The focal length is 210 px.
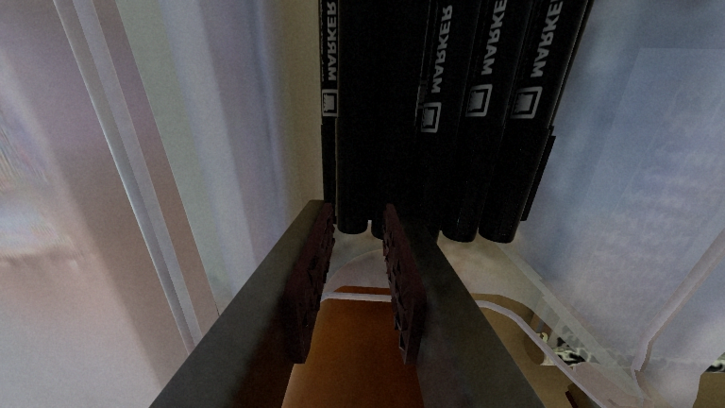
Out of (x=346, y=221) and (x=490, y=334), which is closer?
(x=490, y=334)

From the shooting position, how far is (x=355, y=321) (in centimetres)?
7.8

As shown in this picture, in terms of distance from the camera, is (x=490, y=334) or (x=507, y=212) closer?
(x=490, y=334)

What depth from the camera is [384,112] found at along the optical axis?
0.07m

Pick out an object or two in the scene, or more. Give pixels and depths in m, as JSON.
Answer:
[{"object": "black cylinder", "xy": [351, 156], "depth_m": 0.078}, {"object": "black marker", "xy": [396, 61], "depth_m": 0.068}]

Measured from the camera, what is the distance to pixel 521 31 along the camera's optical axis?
65 mm

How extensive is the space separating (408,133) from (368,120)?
15mm

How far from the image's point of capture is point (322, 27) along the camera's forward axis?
0.251 feet

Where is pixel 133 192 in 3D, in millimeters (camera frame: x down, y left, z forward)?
(-1, 26, 23)

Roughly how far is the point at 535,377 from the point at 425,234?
209 millimetres

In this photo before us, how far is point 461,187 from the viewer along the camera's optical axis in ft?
0.27

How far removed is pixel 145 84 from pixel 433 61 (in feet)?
0.27

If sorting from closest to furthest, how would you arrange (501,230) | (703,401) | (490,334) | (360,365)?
1. (490,334)
2. (360,365)
3. (501,230)
4. (703,401)

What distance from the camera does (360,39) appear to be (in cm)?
6.7

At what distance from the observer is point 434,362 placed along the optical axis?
28 millimetres

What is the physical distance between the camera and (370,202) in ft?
0.31

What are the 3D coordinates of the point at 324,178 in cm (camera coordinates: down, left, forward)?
(-1.2, 1.8, 9.6)

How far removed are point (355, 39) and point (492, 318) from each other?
0.18 metres
